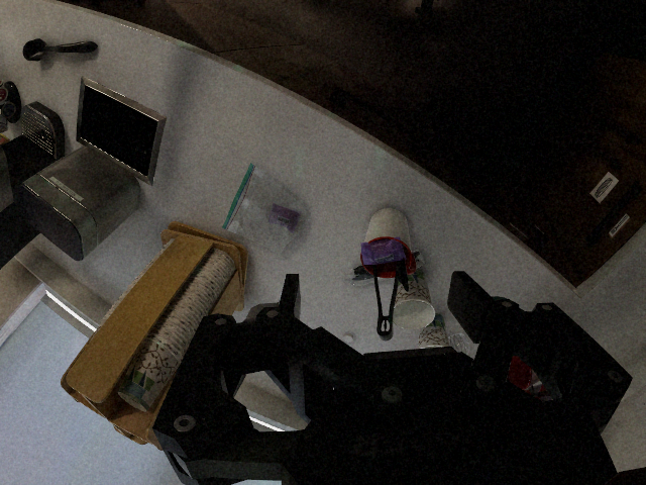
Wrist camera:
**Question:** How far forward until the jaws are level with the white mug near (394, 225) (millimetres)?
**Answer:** 363 millimetres

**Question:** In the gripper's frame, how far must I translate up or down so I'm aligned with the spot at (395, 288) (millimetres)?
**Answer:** 157 millimetres down

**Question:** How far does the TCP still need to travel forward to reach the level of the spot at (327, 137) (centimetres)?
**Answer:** 41.6 centimetres

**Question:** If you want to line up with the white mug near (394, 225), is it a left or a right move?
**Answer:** right

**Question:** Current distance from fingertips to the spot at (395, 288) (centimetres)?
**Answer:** 35.5 centimetres

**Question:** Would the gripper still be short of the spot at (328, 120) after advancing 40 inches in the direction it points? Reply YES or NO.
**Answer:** NO

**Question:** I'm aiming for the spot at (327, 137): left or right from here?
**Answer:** left

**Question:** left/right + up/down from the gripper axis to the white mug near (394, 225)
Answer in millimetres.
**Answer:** 101 millimetres to the right, 67 millimetres down

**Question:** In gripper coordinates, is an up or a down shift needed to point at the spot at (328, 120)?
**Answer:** up

